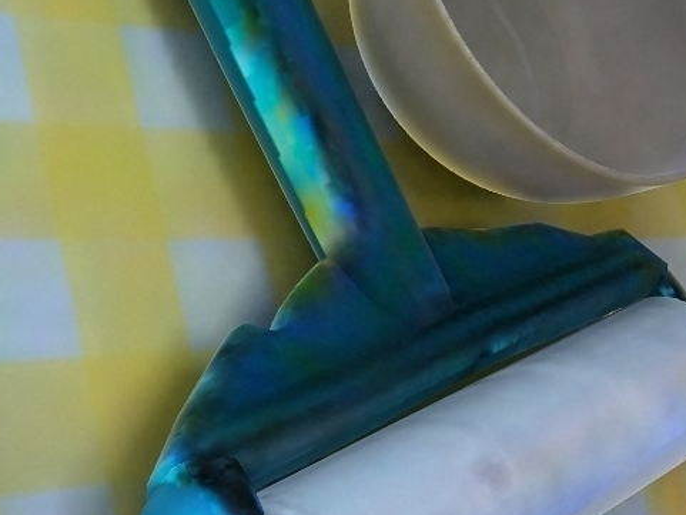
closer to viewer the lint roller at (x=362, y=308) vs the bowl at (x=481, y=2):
The lint roller.
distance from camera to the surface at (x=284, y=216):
42 centimetres.
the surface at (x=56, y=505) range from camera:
35 centimetres.
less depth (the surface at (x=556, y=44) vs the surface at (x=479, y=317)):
The surface at (x=479, y=317).
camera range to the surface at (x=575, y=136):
48 centimetres.
